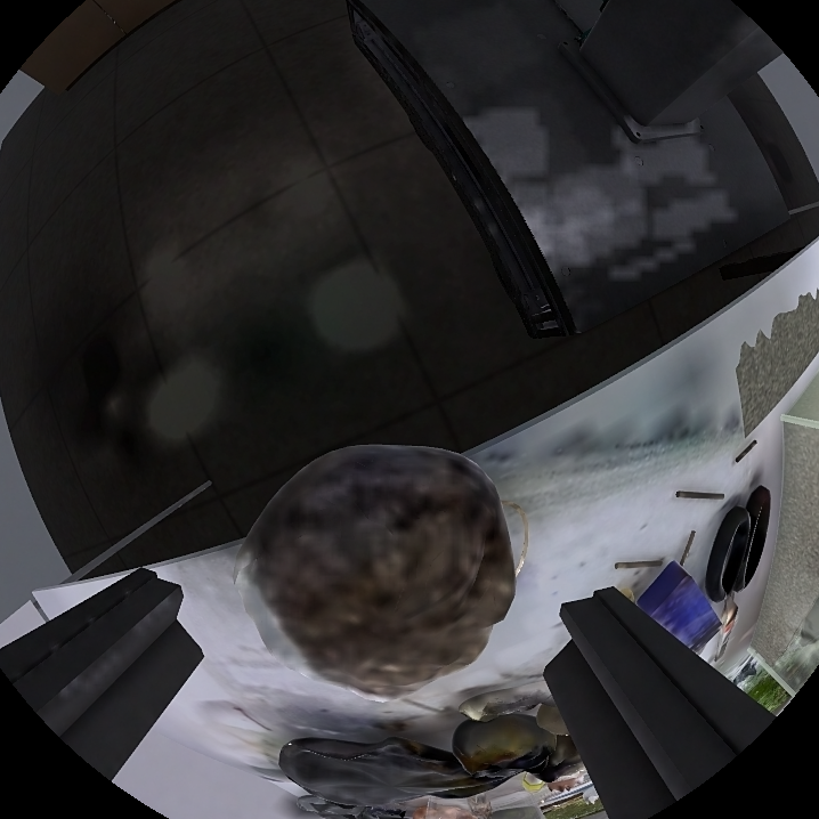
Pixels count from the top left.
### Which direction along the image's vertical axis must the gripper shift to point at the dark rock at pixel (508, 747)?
down

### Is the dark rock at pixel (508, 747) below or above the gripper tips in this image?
below

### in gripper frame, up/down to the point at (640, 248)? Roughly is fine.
19 cm up

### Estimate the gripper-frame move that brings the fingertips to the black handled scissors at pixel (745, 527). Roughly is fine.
18 cm to the right, 2 cm down, 4 cm forward

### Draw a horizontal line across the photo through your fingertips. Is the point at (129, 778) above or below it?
below

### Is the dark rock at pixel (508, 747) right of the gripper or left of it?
right

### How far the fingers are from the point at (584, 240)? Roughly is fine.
35 cm

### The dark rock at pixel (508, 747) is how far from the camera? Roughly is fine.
9 cm

